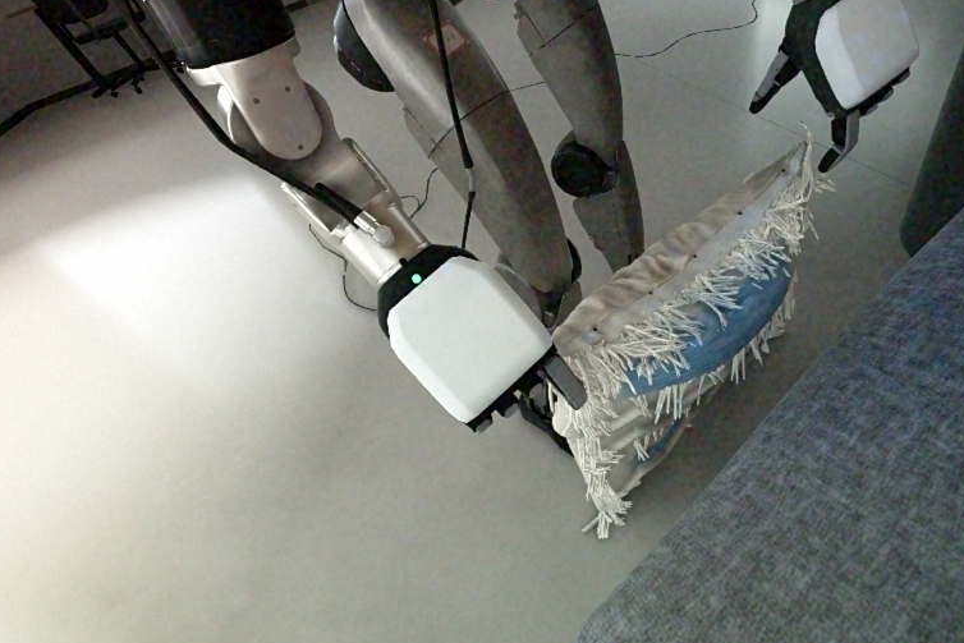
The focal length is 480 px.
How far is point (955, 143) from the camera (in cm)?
73.3
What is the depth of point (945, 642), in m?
0.222
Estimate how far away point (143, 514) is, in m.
0.926
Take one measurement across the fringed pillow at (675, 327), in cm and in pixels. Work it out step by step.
Real span ~ 43.1 cm
Edge pixels: (570, 448), (815, 167)
Span in pixels = sqrt((815 - 570)**2 + (448 - 167)**2) = 373 px
